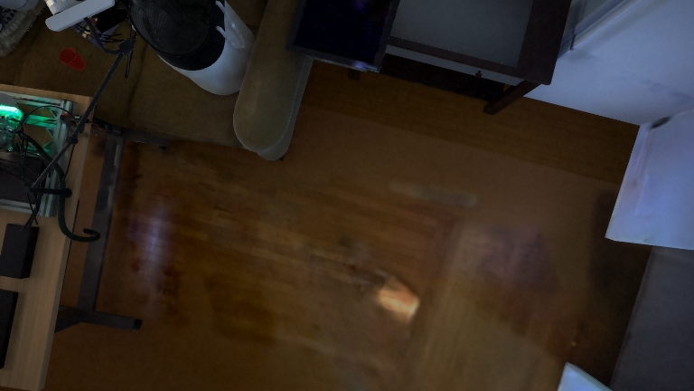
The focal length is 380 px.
What's the distance to the red cup near <71, 56> from the camera position in m?
1.8 m

From the camera, how far is the spot at <236, 226> in m?
2.2 m

What's the depth to the spot at <19, 155> in m?
1.5 m

Could you tell me how far apart the red cup near <71, 56> and the spot at <236, 226> really are in m?
1.1 m

Could you check if the spot at <9, 385> is closer to the camera than 0.69 m? True or false?
False

